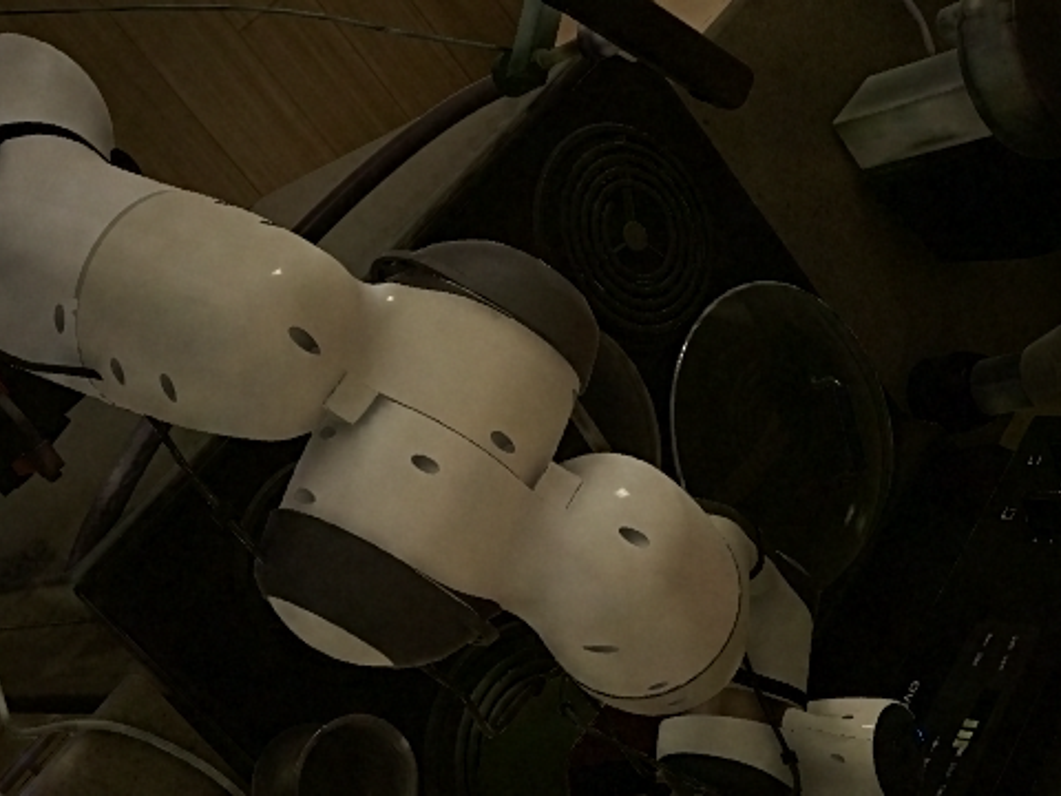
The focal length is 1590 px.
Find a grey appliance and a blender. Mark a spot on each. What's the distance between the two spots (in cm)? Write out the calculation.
Grey appliance: at (1035, 140), depth ≈ 158.2 cm
Blender: at (931, 383), depth ≈ 176.2 cm
Difference in the image plane ≈ 25.0 cm
Depth difference = 176.2 − 158.2 = 18.0 cm
Straight-line distance = √(difference in the image plane² + depth difference²) = √(25.0² + 18.0²) = 30.8 cm
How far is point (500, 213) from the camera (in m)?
1.419
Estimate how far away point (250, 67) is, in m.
2.370
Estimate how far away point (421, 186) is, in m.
1.488
